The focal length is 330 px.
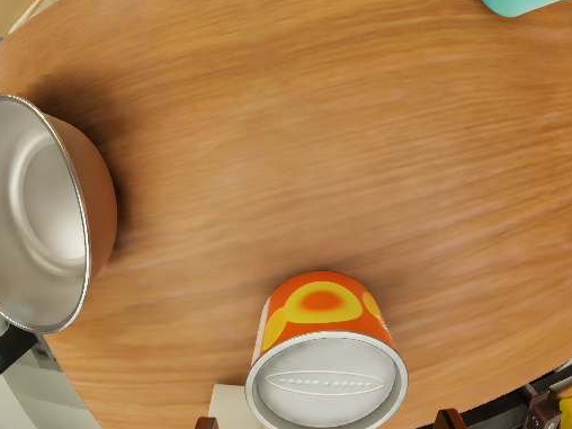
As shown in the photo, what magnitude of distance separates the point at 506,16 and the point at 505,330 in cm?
19.2

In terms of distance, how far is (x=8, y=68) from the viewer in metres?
0.14

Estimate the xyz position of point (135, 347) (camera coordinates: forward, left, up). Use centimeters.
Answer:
(18.2, 9.6, -8.6)

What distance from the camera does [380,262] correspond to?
0.16 meters

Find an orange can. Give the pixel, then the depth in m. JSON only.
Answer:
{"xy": [340, 300], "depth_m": 0.133}

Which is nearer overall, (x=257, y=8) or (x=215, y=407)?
(x=257, y=8)

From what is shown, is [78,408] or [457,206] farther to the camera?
[78,408]

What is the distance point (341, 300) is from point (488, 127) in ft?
0.38

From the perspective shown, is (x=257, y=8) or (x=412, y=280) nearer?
(x=257, y=8)

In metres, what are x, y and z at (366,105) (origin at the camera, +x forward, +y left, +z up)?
(0.144, -0.038, 0.051)

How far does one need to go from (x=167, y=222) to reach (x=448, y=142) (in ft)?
0.49

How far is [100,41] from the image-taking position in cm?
14.1

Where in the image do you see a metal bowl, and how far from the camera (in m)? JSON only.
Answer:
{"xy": [27, 235], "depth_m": 0.167}

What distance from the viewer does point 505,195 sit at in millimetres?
150

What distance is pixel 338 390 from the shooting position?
123mm

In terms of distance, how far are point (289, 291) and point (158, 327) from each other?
0.291 ft

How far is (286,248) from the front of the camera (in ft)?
0.53

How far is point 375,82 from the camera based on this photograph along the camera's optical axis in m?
0.14

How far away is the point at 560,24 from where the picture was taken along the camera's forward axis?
0.12 metres
